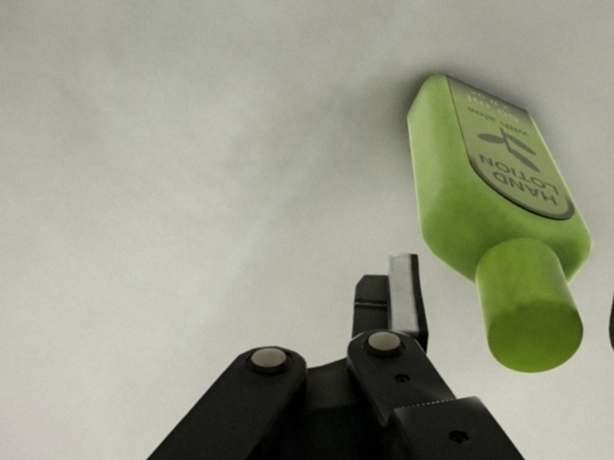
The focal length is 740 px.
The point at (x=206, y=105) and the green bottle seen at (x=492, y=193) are 11.9 centimetres apart.
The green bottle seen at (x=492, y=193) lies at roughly 17.4 centimetres from the camera.
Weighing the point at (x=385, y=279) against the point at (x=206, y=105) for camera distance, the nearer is the point at (x=385, y=279).
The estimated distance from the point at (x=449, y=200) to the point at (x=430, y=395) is 7.5 centimetres.
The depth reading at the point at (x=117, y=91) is 25.7 centimetres.
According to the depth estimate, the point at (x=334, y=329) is 30.6 centimetres from the camera.
